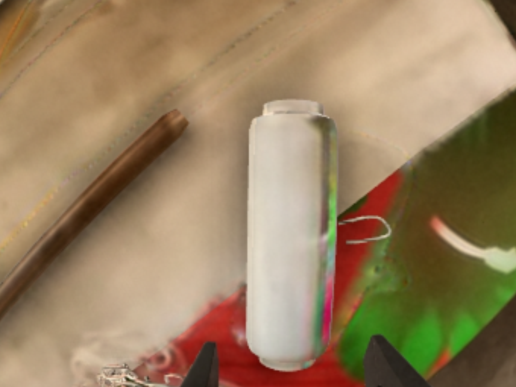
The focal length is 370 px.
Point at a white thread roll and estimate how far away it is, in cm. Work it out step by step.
Pixel: (298, 299)
Opposite edges: (247, 234), (336, 236)
Size in pixels = sqrt((336 - 247)^2 + (236 - 234)^2) = 89 px
Real size: about 2.4 cm
Distance from the camera = focal length * real size / size in pixels = 370 * 2.4 / 89 = 10.0 cm
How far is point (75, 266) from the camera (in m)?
0.11
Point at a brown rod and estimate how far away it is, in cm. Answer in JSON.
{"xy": [32, 269], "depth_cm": 10.1}
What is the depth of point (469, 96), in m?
0.12
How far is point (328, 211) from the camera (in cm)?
9.6
